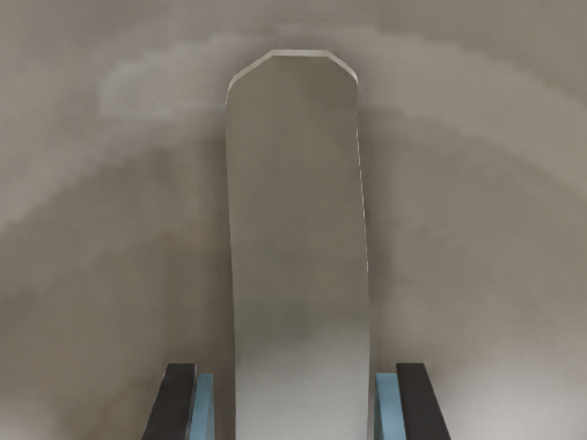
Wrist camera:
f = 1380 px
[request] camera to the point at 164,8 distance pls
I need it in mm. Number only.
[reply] 198
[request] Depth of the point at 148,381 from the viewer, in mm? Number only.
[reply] 226
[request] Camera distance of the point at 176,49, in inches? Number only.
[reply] 7.9
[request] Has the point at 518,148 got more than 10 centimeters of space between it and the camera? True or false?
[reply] True
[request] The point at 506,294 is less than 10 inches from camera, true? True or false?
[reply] True
